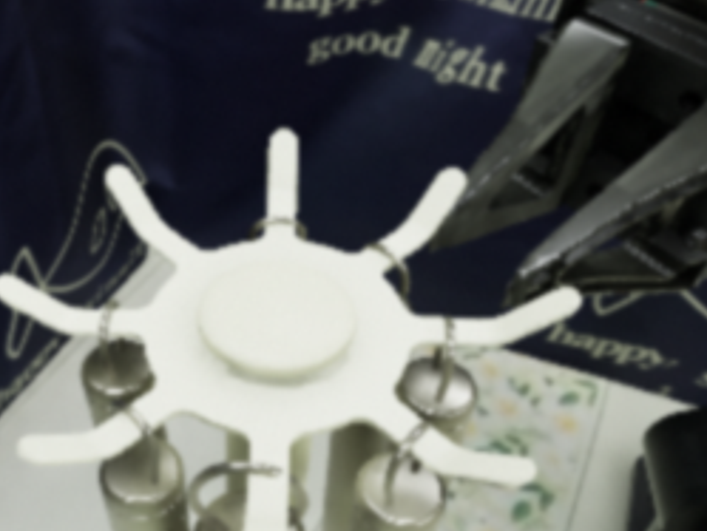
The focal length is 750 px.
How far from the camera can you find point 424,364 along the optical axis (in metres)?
0.148

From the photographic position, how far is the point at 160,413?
0.386ft

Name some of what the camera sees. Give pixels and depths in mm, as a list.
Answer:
- hanging kitchen utensil [157, 472]: 121 mm
- white utensil rack [285, 370]: 122 mm

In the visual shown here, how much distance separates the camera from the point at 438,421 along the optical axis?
14.0 cm

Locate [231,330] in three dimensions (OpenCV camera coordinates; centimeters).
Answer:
(-2.2, 1.1, 12.5)

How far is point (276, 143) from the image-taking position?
6.50 inches

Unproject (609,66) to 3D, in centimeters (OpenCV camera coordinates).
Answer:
(6.9, -5.5, 23.4)

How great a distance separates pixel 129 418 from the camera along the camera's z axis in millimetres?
116

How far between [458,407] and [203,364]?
0.048 metres

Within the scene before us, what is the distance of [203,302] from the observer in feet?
0.429

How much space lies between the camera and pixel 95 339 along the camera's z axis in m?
0.674

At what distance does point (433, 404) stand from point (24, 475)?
518mm

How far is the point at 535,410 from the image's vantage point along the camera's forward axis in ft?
2.186

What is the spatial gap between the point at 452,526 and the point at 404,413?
48.3cm
